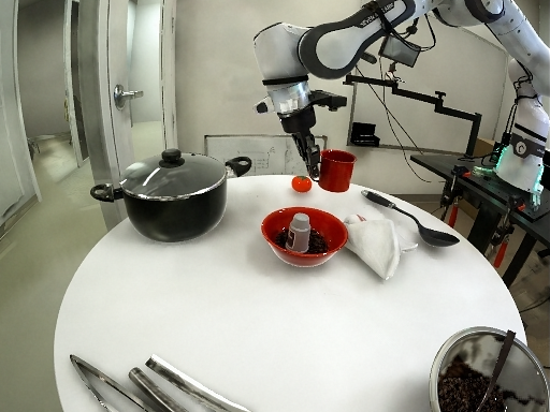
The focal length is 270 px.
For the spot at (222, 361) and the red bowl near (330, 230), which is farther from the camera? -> red bowl near (330, 230)
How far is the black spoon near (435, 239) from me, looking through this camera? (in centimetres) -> 50.4
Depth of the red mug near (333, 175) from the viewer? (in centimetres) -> 59.9
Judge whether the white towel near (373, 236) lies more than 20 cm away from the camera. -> Yes.
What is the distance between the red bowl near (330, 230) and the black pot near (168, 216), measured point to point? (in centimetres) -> 32.2
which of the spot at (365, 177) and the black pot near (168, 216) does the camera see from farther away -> spot at (365, 177)
